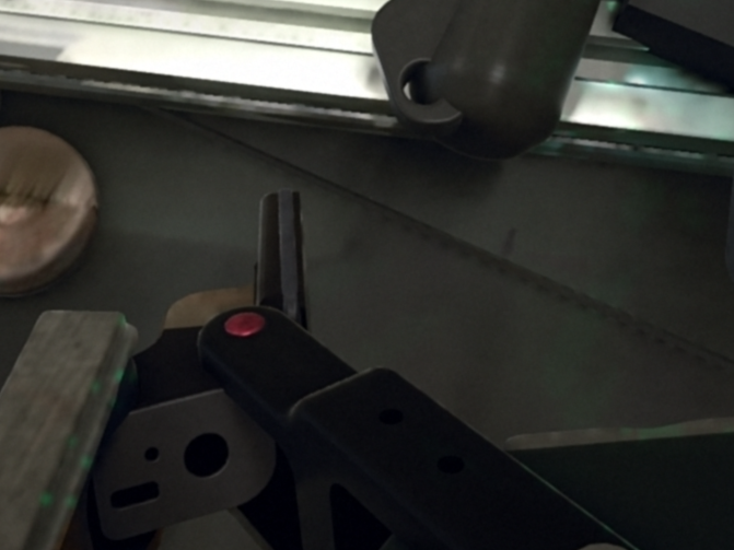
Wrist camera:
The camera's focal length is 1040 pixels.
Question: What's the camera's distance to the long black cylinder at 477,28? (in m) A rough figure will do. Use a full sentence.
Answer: Along the camera's viewing axis, the long black cylinder at 477,28 is 0.26 meters out.

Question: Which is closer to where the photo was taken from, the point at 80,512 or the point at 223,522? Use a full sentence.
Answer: Of the point at 80,512 and the point at 223,522, the shallower in depth is the point at 80,512.

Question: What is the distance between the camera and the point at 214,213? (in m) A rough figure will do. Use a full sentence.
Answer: The depth of the point at 214,213 is 0.35 meters.

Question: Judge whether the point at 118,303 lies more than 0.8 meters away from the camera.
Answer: No

